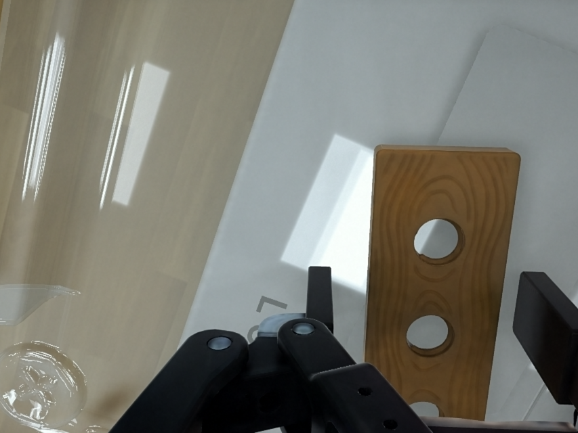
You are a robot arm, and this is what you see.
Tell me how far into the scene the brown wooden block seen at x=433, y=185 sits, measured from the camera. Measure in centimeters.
Approx. 14.3 cm
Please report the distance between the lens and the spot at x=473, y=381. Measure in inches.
Approx. 6.3 in
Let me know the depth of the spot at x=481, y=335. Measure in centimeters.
Approx. 15.5 cm
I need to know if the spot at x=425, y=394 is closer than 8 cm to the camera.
No
